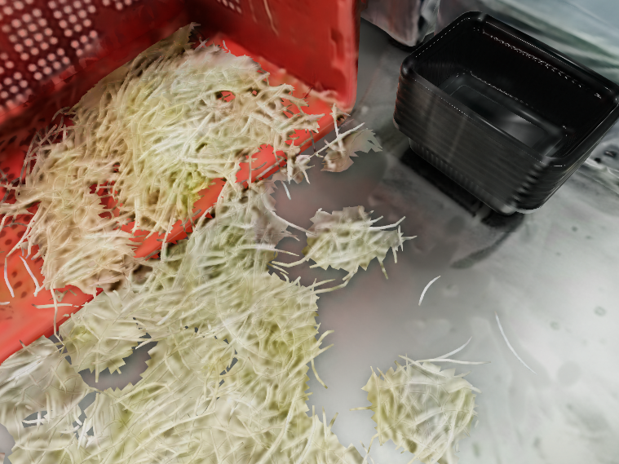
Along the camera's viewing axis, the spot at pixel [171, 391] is 475 millimetres out.
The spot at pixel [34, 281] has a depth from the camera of 528 millimetres.
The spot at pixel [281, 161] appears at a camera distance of 610 millimetres.
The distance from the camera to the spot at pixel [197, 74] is 637 millimetres.
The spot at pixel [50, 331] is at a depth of 513 millimetres.
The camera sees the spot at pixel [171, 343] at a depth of 505 millimetres.
